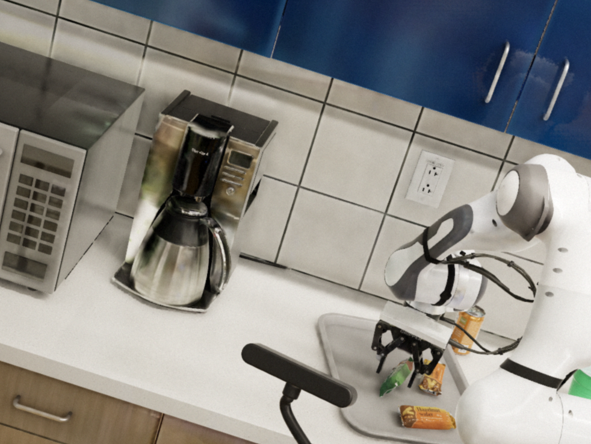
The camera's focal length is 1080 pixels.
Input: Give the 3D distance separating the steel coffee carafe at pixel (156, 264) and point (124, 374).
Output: 0.9 ft
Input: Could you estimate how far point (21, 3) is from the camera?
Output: 7.6 ft
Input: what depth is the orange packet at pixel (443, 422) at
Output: 6.7 ft
